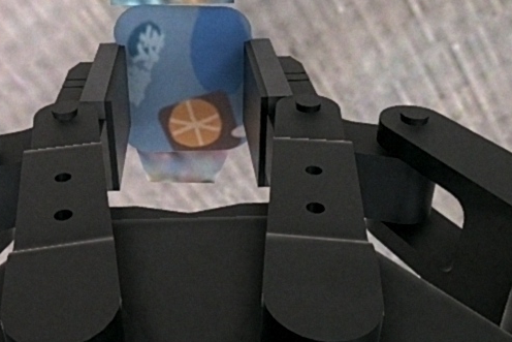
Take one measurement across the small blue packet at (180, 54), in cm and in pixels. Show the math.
Actual span ≈ 2.9 cm
Edge pixels: (126, 58), (243, 51)
Span in pixels = √((243 - 126)² + (58 - 51)²) = 117 px
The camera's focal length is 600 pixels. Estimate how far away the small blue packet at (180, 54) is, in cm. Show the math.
Distance from the camera = focal length × actual span / span in pixels = 600 × 2.9 / 117 = 14.9 cm
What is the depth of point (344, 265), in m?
0.064
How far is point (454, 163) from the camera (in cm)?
9.5
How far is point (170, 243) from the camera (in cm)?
8.1
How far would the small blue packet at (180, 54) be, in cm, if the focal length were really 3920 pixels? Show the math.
Distance from the camera = focal length × actual span / span in pixels = 3920 × 2.9 / 117 = 97.2 cm
